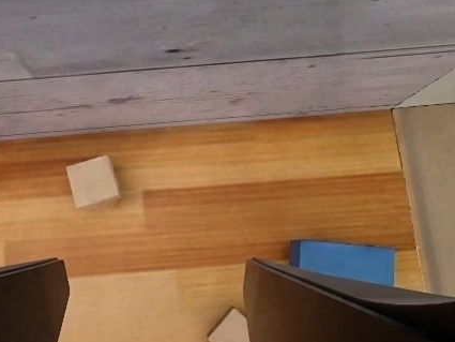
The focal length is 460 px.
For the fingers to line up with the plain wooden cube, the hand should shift 0.050 meters left.
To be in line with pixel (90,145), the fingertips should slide 0.063 meters left.
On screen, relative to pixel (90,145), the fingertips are lower.
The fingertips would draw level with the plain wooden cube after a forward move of 0.161 meters.
